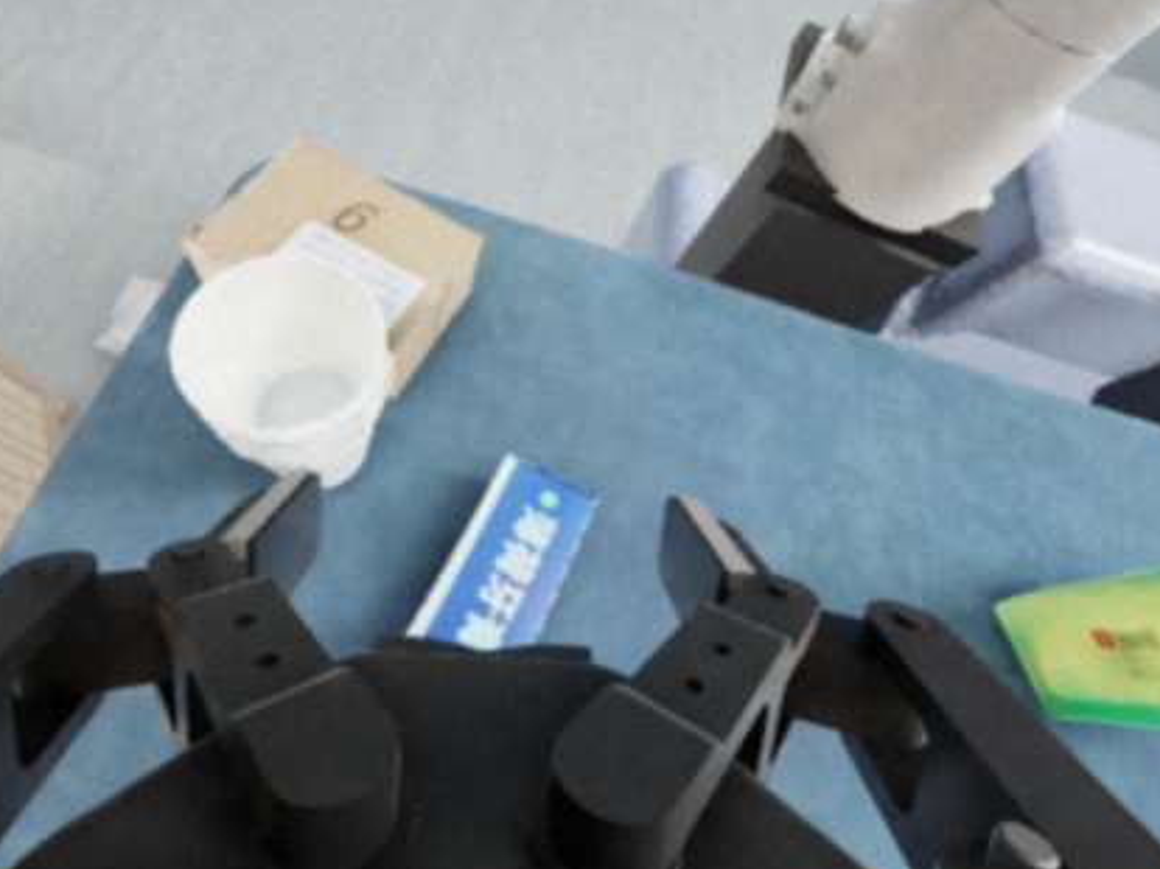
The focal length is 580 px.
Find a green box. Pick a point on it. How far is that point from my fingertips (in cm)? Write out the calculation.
Where the fingertips would meet: pixel (493, 512), depth ≈ 15.0 cm
Green box: pixel (1124, 676), depth ≈ 28.7 cm
Ahead = object depth − fingertip depth = 28.7 − 15.0 = 13.7 cm
Right of the fingertips ≈ 30.9 cm
Down from the fingertips ≈ 11.6 cm
Total distance = √(ahead² + right² + down²) = √(13.7² + 30.9² + 11.6²) = 35.7 cm
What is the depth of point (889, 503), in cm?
36.5
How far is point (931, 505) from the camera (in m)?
0.37
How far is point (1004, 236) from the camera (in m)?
0.52
